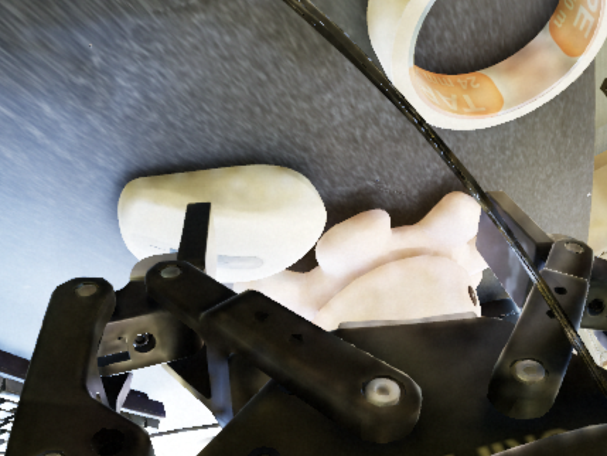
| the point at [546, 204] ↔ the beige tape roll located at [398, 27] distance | 23 cm |
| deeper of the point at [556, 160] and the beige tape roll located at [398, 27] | The point at [556, 160] |
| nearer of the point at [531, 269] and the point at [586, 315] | The point at [531, 269] |
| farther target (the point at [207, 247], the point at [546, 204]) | The point at [546, 204] |
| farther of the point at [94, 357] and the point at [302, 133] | The point at [302, 133] |
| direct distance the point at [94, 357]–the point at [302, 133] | 15 cm |
